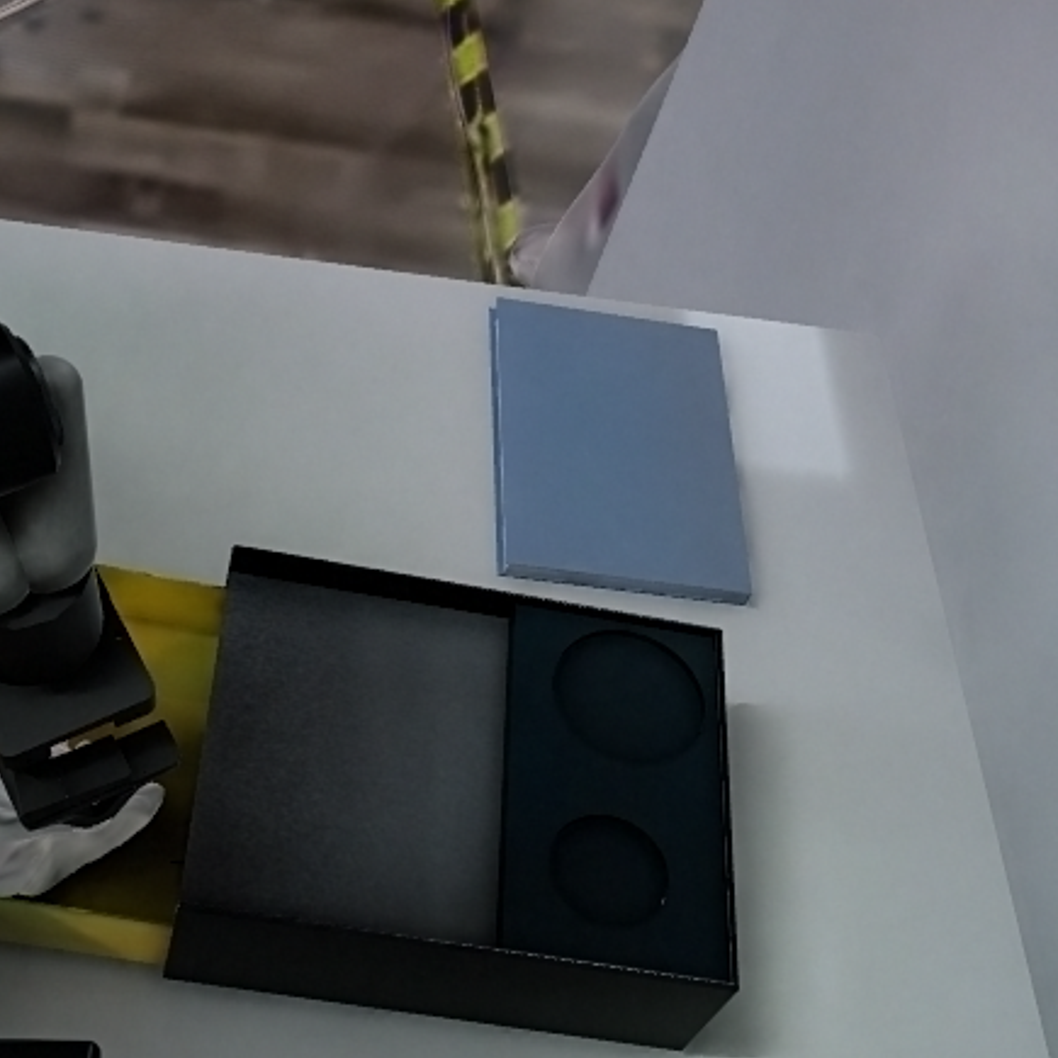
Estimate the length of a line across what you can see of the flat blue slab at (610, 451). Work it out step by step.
Real size: about 14.9 cm
Endpoints: (493, 455), (732, 447)
Apparent size = sqrt((732 - 493)^2 + (455 - 447)^2) = 239 px
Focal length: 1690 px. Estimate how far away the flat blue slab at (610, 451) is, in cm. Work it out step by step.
Depth = focal length * real size / apparent size = 1690 * 14.9 / 239 = 105.4 cm
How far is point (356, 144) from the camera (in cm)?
227.3
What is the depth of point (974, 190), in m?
1.02
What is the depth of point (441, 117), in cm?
233.7
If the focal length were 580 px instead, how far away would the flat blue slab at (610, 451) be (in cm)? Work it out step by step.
Depth = focal length * real size / apparent size = 580 * 14.9 / 239 = 36.2 cm
